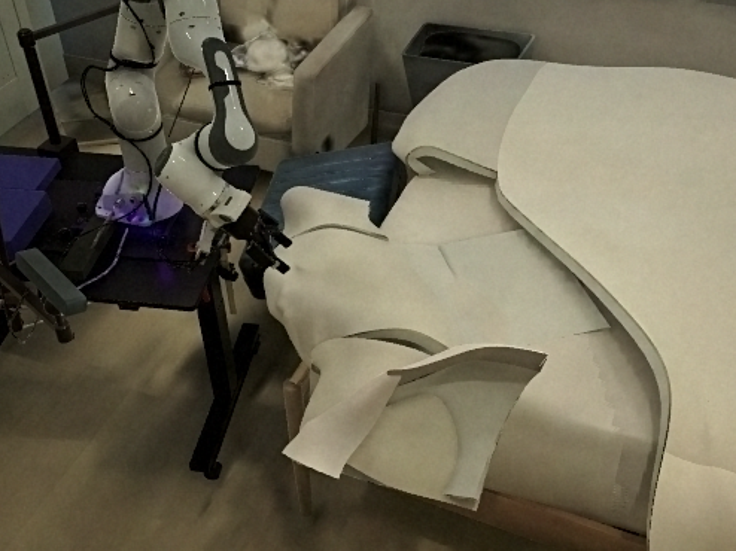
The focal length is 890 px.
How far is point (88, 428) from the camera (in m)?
2.80
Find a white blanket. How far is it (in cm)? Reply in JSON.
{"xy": [648, 200], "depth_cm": 247.8}
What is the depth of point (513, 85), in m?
2.92
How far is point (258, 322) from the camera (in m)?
3.17
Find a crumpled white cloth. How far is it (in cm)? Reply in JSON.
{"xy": [277, 73], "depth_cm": 349.1}
